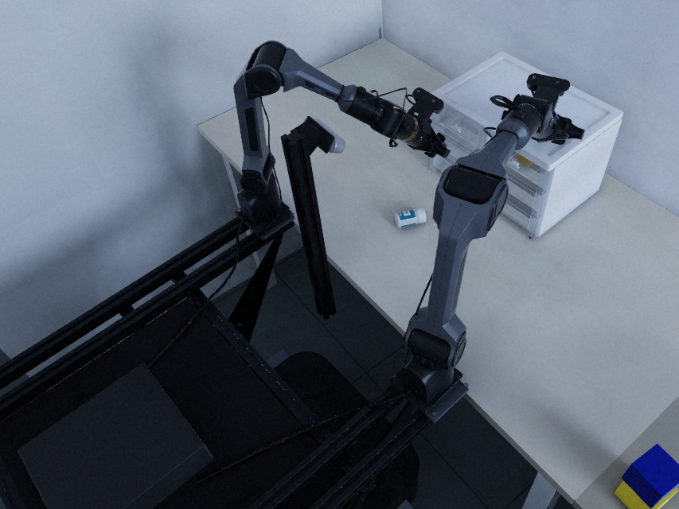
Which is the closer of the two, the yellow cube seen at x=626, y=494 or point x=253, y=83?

the yellow cube seen at x=626, y=494

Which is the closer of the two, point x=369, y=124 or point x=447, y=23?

point x=369, y=124

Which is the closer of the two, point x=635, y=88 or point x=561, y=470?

point x=561, y=470

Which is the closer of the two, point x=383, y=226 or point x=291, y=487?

point x=291, y=487

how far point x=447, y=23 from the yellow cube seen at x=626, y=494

1.289 metres

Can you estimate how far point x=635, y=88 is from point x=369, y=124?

0.613 metres

